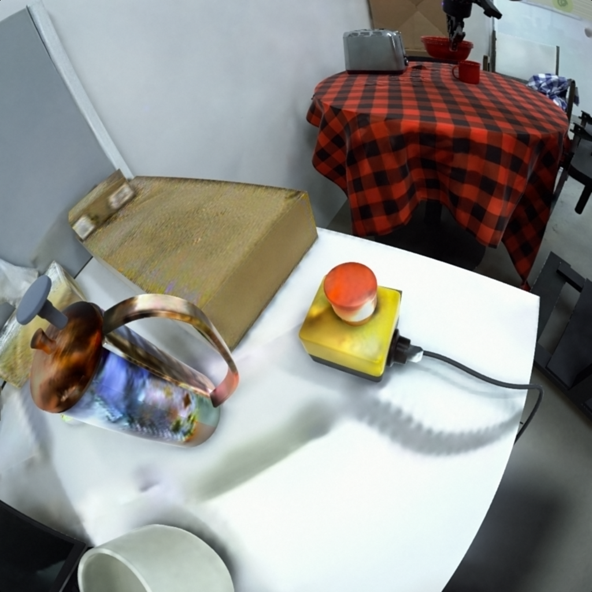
### Now find how far the flat carton at [232, 226] is from the silver toaster at [377, 58].
about 0.997 meters

### So how far away from us is the silver toaster at [377, 58] in this picture?
about 0.779 meters

### The coffee press lid at [54, 392] vs the small carton at [84, 220]: is the first one nearer the camera? (Y/N)
Y

### I'm wondering how far the coffee press lid at [54, 392] is from the small carton at [84, 220].
about 0.403 meters

### What depth does the camera see the spot at [296, 122] at?
about 0.993 meters

### distance from camera to the emergency stop button at [347, 307]?
about 0.192 meters

